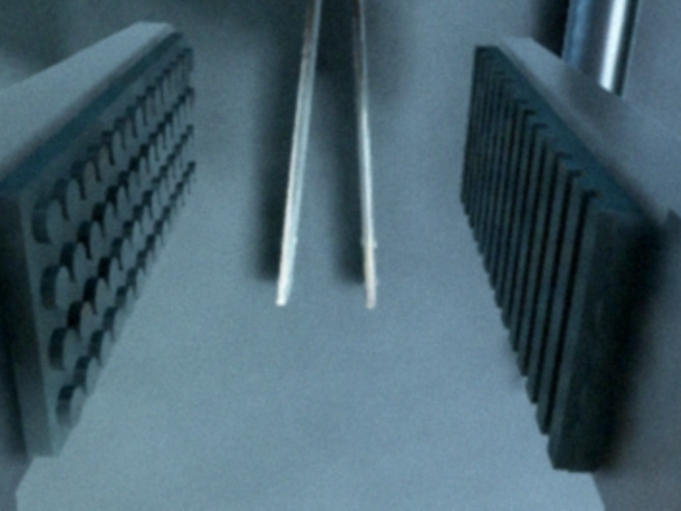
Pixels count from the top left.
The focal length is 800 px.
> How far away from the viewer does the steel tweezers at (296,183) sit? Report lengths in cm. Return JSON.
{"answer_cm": 13.6}
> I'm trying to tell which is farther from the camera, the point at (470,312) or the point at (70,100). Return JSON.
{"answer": "point at (470,312)"}
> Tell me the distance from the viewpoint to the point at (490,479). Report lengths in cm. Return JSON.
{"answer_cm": 17.6}
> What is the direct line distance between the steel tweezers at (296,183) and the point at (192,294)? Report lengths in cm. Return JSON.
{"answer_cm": 3.5}
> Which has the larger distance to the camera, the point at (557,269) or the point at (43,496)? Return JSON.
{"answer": "point at (43,496)"}
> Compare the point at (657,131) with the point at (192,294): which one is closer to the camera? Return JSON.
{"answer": "point at (657,131)"}
